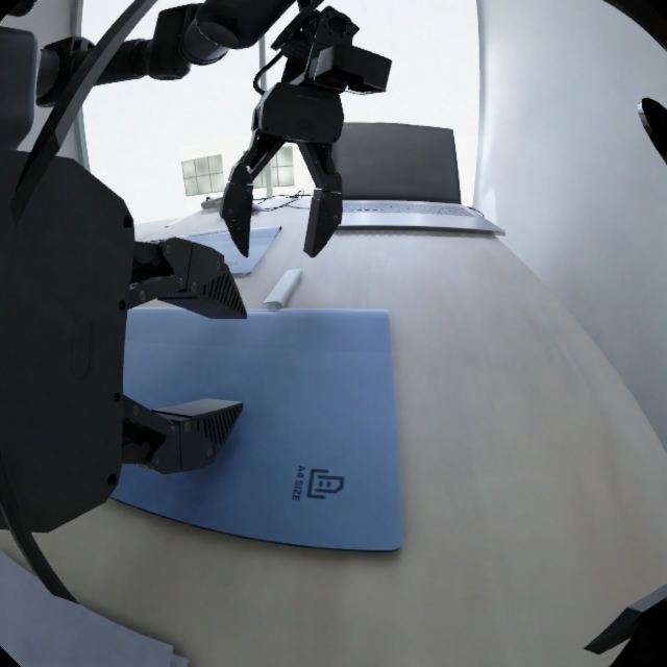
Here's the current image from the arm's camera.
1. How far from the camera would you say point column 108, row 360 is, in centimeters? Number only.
6.5
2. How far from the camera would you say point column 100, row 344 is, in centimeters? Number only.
6.2
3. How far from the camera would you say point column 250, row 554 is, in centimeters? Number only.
12.7
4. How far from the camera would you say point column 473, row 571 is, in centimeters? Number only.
11.3
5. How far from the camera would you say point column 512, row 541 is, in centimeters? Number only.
12.2
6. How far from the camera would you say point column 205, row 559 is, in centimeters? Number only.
12.3
